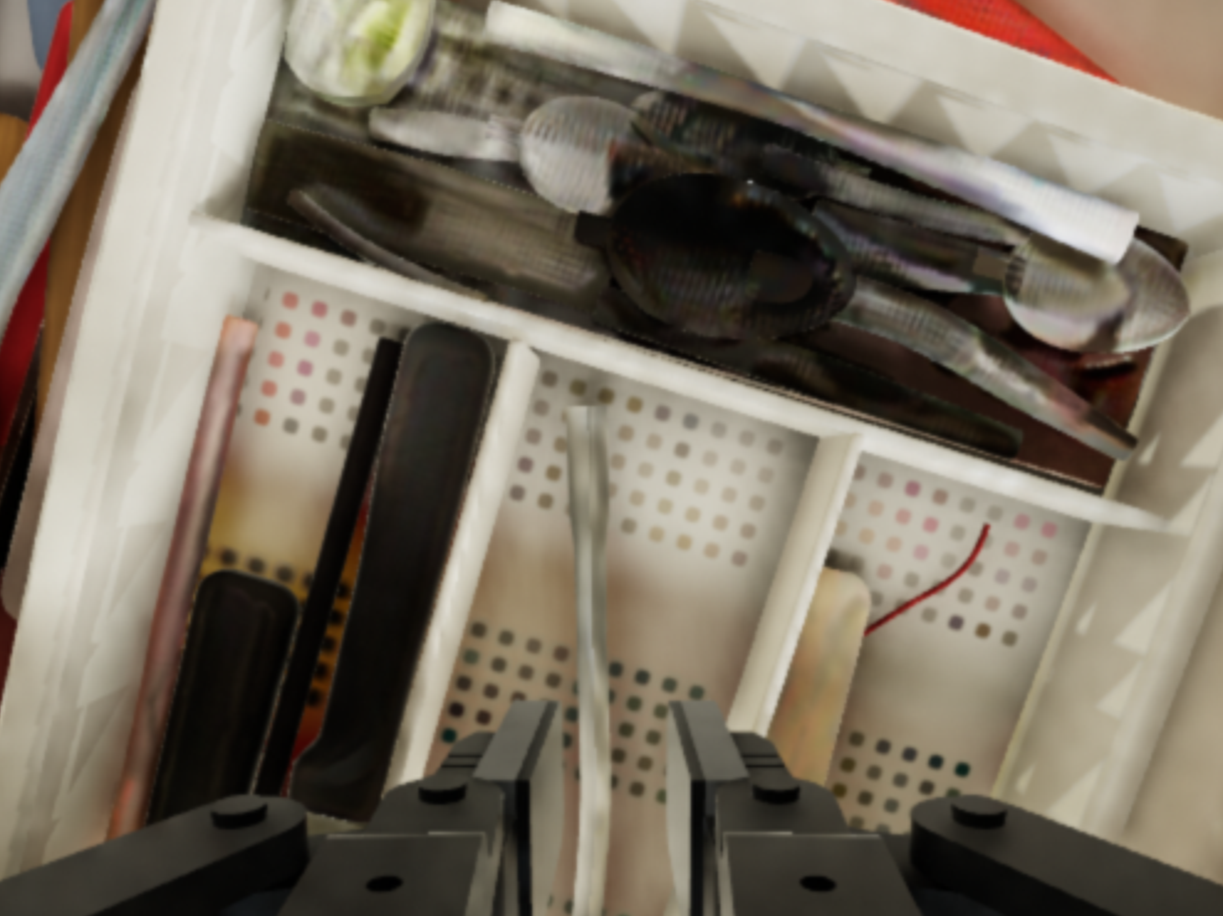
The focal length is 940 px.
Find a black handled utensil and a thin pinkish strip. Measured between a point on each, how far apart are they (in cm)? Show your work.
Black handled utensil: at (229, 731), depth ≈ 19.6 cm
Thin pinkish strip: at (181, 583), depth ≈ 19.3 cm
Difference in the image plane ≈ 3.2 cm
Depth difference = 19.6 − 19.3 = 0.3 cm
Straight-line distance = √(difference in the image plane² + depth difference²) = √(3.2² + 0.3²) = 3.2 cm
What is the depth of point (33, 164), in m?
0.175
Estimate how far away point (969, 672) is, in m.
0.203
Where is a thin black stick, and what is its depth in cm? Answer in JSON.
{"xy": [332, 533], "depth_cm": 19.2}
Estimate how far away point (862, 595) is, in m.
0.194
